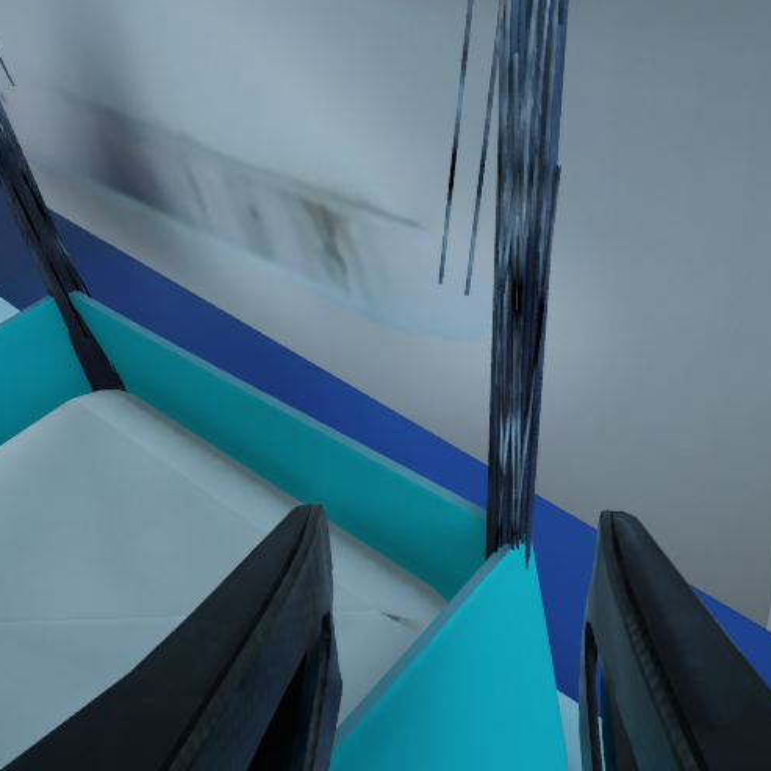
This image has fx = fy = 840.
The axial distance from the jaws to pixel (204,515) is 10 cm.
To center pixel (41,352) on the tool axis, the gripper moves 15 cm to the left and 8 cm down.
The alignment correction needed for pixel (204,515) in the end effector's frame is 7 cm to the left and 9 cm down.
